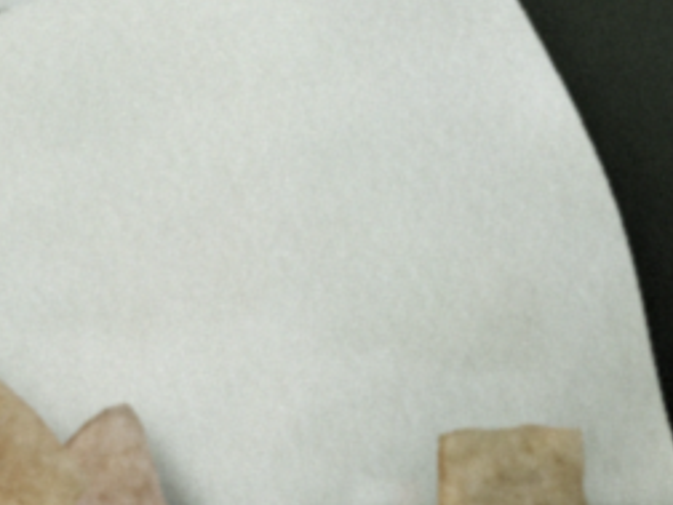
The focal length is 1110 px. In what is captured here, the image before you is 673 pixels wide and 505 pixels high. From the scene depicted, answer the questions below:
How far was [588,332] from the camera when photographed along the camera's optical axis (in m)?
0.14

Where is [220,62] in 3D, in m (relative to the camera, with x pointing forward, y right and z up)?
(0.140, -0.014, 0.024)

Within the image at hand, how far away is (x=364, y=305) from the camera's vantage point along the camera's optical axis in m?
0.14

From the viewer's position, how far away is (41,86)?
5.63 inches

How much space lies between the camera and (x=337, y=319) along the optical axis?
0.14m

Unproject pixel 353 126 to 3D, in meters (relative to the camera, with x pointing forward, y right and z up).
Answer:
(0.138, 0.002, 0.016)

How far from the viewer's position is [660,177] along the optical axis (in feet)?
0.45

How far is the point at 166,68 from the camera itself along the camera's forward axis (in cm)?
14.1

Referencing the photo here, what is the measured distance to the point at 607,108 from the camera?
13.8 centimetres

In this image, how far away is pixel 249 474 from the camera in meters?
0.14

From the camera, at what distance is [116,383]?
0.467 ft

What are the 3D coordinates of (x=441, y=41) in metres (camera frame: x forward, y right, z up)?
(0.137, 0.013, 0.026)
